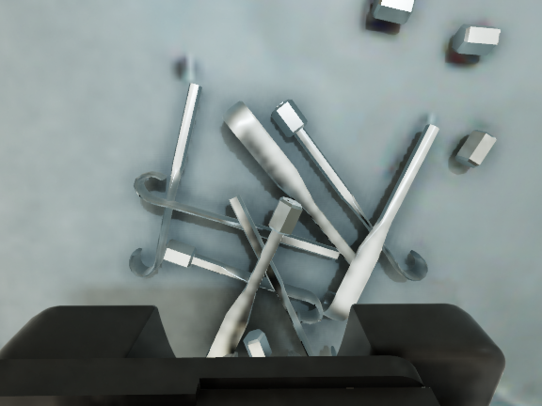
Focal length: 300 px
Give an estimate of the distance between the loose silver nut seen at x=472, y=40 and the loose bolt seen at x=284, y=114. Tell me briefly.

Looks like 0.079 metres.

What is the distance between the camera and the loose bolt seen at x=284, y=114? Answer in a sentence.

I'd estimate 0.123 metres.

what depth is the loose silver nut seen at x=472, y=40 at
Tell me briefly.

Somewhere near 0.117 metres.

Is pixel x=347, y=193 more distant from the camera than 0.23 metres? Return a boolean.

false

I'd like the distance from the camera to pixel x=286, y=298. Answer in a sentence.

I'd say 0.132 metres.

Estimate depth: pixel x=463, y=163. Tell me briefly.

Maybe 0.134 metres.

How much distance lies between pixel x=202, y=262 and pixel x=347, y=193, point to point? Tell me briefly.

0.072 metres or so.

